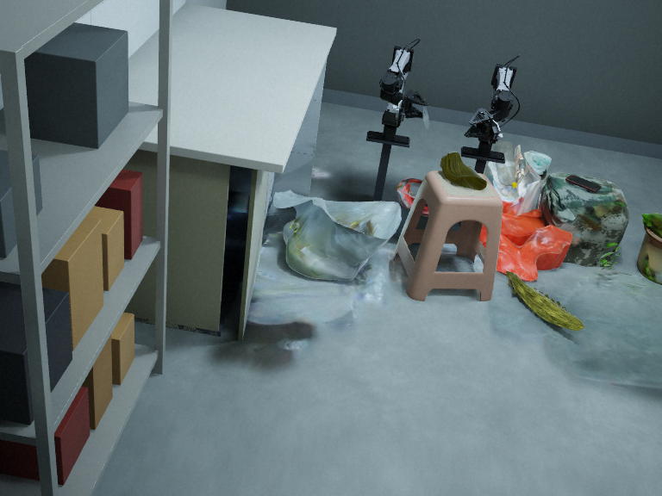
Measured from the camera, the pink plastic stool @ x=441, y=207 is 3.30 m away.
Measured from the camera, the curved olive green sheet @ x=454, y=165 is 3.41 m away.
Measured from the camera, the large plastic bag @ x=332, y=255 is 3.50 m away.
